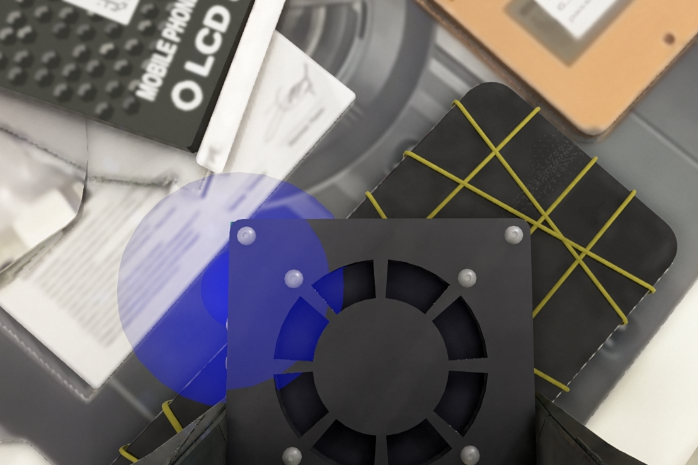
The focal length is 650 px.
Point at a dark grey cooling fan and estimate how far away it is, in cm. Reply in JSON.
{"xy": [322, 412], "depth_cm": 13.5}
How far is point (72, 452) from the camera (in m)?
0.177
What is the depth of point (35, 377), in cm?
18.0
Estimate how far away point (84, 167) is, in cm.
18.5
